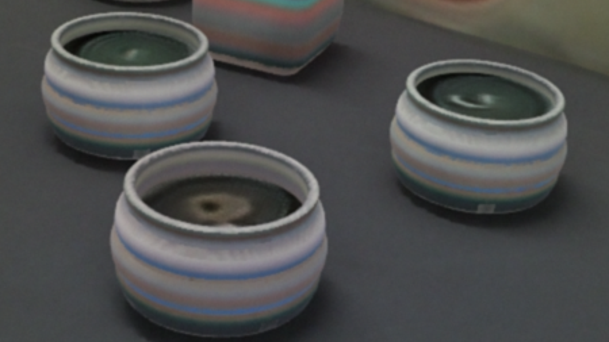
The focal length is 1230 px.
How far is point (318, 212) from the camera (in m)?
0.362
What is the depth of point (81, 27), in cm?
46.5
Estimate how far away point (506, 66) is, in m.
0.462
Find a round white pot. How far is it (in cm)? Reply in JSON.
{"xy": [94, 102], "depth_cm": 43.2}
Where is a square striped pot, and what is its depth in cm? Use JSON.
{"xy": [297, 0], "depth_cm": 50.6}
